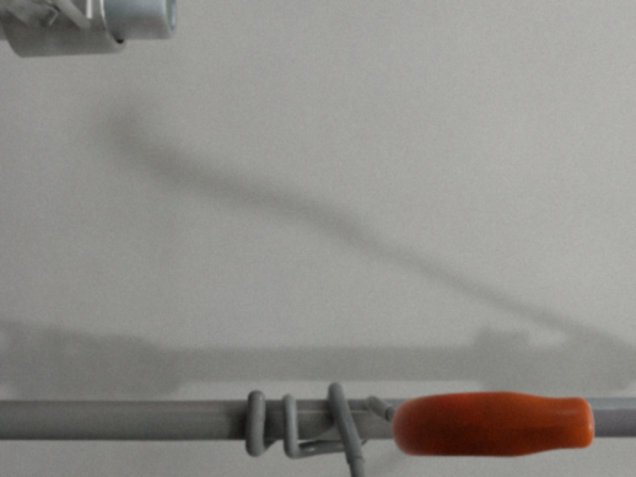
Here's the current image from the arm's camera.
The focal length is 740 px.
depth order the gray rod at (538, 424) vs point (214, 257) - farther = point (214, 257)
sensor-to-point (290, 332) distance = 66.4 cm
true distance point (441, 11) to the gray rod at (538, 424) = 48.2 cm
